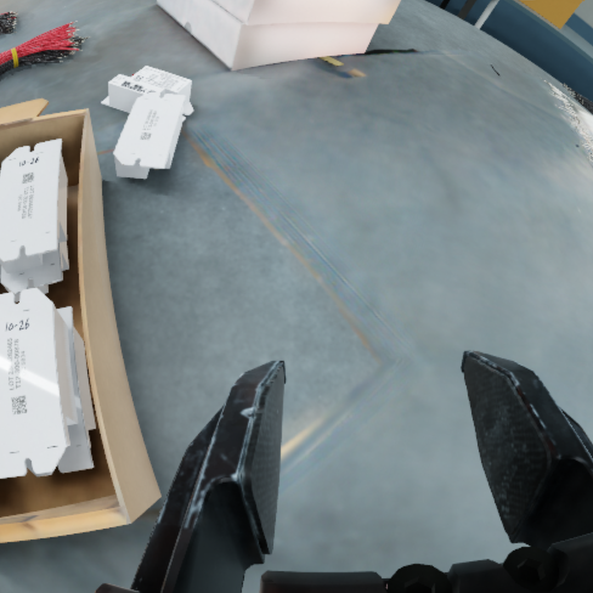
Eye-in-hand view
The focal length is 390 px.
Q: sideways move needed to align with the surface at (170, 117) (centimeters)? A rough figure will do.
A: 13 to the left
Q: Give the lateral move that would center the gripper on the surface at (0, 219). In centimeters, please. A rough figure will do.
A: 19 to the left
Q: Give the end-effector-frame move to the surface at (43, 400), all three parts. In centimeters, please. A rough figure will do.
A: 13 to the left, then 3 down, then 1 forward
